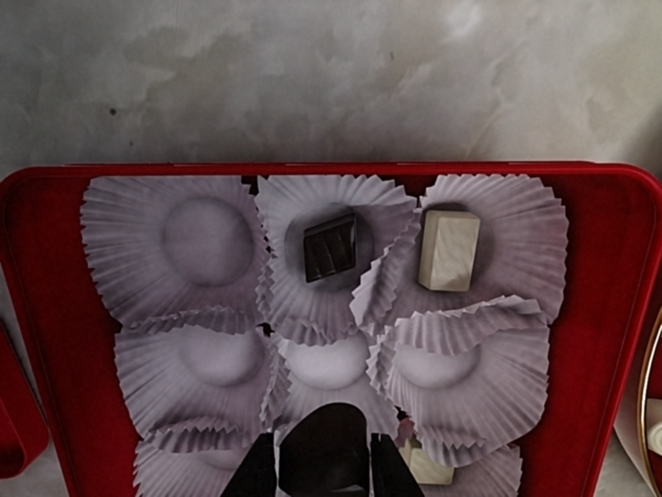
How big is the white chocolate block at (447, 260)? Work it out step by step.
Physical size ~ 3.5 cm
Endpoints: (444, 290), (453, 211)
Size in the image = sqrt((453 - 444)**2 + (290 - 211)**2) = 80 px
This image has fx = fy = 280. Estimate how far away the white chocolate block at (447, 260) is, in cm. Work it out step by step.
Distance = focal length * physical size / size in the image = 280 * 3.5 / 80 = 12.2 cm
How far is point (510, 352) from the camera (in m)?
0.127
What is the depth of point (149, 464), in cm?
13.9
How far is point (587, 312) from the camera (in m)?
0.096
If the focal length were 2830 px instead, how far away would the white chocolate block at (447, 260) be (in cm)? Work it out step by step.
Distance = focal length * physical size / size in the image = 2830 * 3.5 / 80 = 123.8 cm
